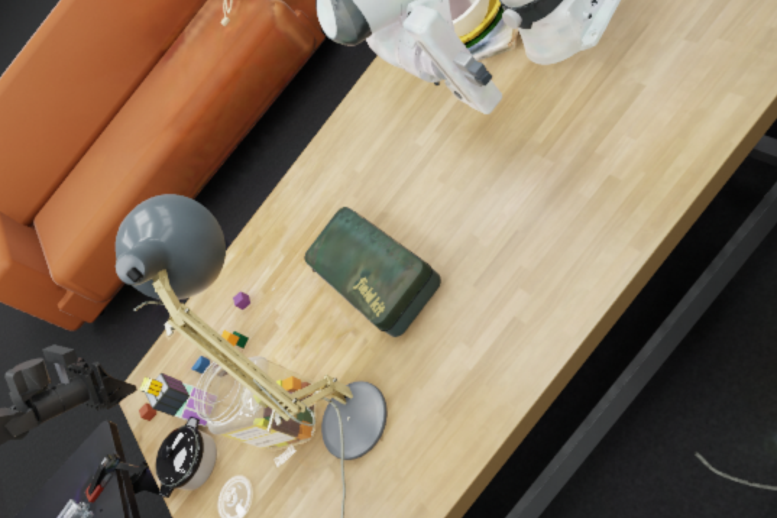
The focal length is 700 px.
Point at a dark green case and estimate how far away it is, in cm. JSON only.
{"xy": [374, 271], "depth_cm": 127.7}
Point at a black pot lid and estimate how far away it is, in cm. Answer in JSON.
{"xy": [185, 442], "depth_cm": 138.4}
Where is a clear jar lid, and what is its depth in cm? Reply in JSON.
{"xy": [239, 501], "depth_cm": 130.7}
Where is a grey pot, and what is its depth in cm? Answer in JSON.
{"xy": [200, 475], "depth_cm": 138.1}
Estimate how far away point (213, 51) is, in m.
2.933
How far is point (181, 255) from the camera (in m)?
0.990
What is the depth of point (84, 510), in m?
1.478
